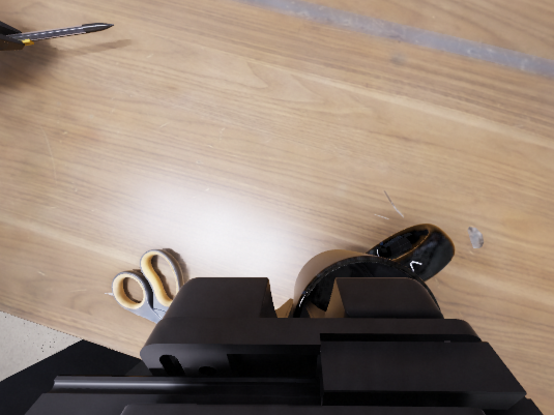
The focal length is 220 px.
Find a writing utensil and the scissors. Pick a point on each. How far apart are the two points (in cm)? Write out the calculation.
Writing utensil: pixel (49, 34), depth: about 24.2 cm
Scissors: pixel (153, 304), depth: about 25.4 cm
Difference across the image: about 32.4 cm
Depth difference = 25.4 - 24.2 = 1.2 cm
Straight-line distance = sqrt(difference across the image^2 + depth difference^2) = sqrt(32.4^2 + 1.2^2) = 32.4 cm
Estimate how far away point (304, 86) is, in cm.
26.4
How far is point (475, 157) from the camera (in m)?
0.257
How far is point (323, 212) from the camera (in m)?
0.263
